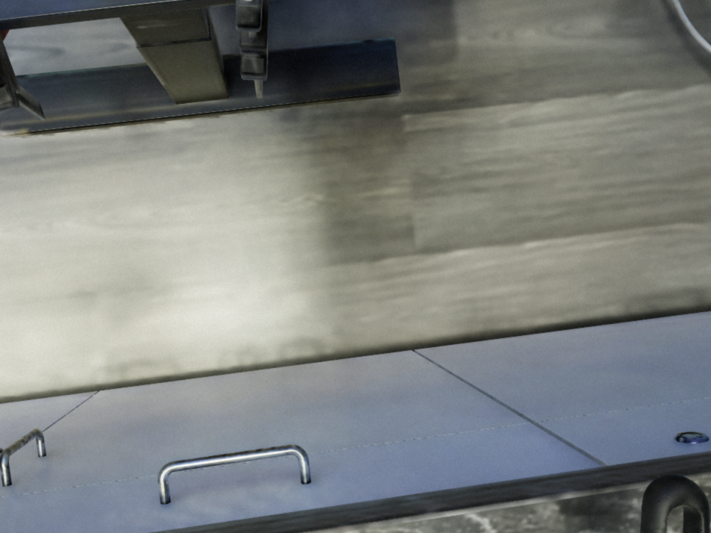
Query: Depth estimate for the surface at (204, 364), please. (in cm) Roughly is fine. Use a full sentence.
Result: The surface at (204, 364) appears at a camera distance of 128 centimeters.
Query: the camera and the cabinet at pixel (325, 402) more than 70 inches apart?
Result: no
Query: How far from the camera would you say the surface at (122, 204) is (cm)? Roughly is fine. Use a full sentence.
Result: The surface at (122, 204) is at a depth of 126 centimeters.
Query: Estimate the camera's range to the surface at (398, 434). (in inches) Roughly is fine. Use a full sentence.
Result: The depth of the surface at (398, 434) is 26 inches.
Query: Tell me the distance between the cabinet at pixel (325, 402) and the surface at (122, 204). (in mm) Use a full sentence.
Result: As the crow flies, the cabinet at pixel (325, 402) to the surface at (122, 204) is 589 millimeters.
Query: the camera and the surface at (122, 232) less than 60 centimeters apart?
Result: no
